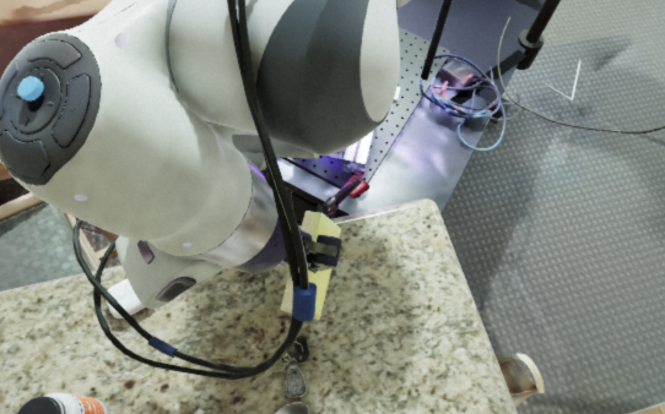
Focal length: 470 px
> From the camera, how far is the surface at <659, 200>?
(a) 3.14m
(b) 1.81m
b
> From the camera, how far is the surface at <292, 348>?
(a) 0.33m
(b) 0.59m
b
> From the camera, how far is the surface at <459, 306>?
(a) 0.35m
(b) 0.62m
b
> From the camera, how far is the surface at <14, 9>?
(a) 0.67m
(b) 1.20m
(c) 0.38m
b
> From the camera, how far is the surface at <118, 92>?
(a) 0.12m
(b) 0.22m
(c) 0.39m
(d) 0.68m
b
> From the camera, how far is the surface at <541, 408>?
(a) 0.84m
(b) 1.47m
b
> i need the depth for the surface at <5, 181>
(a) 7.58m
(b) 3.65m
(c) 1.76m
c
